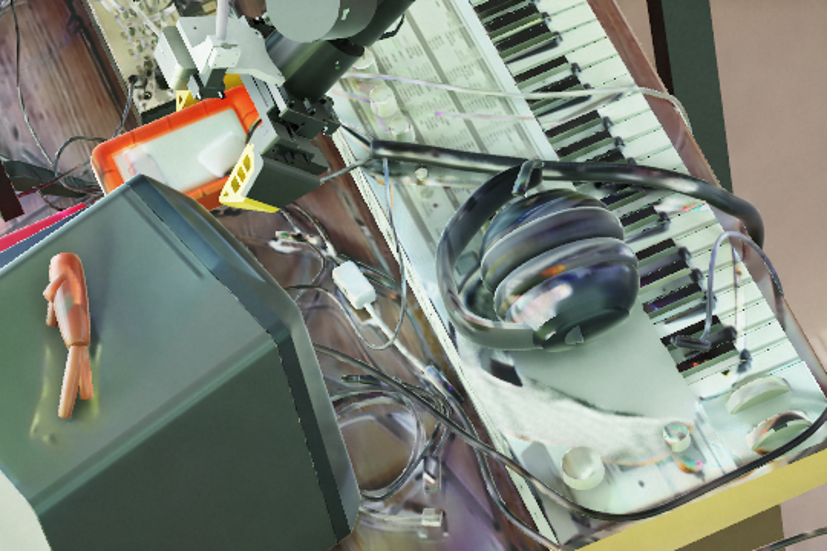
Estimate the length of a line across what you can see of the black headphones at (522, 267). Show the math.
Physical size ≈ 13.8 cm
Opposite edges: (442, 304), (621, 223)
Apparent size = √((621 − 442)² + (304 − 223)²) = 196 px
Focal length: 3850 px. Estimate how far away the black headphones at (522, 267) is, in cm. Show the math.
Distance from the camera = focal length × physical size ÷ apparent size = 3850 × 13.8 ÷ 196 = 271.1 cm
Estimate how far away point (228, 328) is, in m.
2.506
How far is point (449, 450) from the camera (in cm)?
275.6
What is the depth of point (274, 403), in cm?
254.4
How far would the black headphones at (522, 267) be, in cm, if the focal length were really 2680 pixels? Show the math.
Distance from the camera = focal length × physical size ÷ apparent size = 2680 × 13.8 ÷ 196 = 188.7 cm
